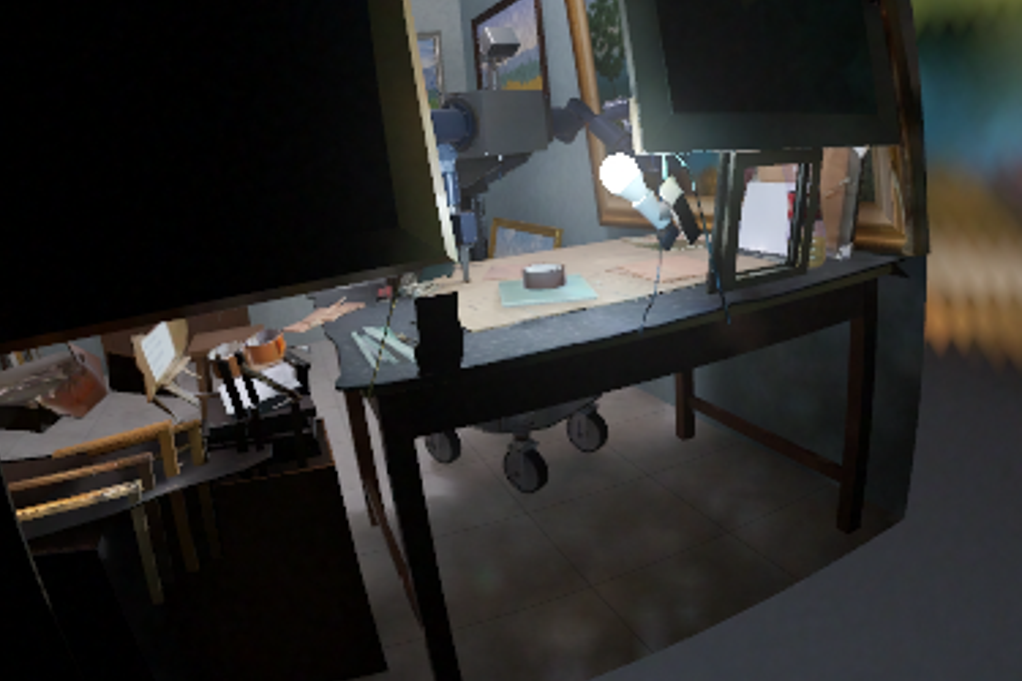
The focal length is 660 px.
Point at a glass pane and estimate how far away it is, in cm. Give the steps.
Location: (570, 292)
Edges: (498, 294), (588, 285)
Size in pixels = √((588 − 498)² + (294 − 285)²) = 90 px
True size ≈ 19.9 cm
Distance = focal length × true size ÷ size in pixels = 660 × 19.9 ÷ 90 = 145.9 cm
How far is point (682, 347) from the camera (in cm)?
126.3
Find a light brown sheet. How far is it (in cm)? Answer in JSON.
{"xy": [682, 268], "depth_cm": 156.2}
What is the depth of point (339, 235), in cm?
93.5
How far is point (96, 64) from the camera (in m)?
0.775
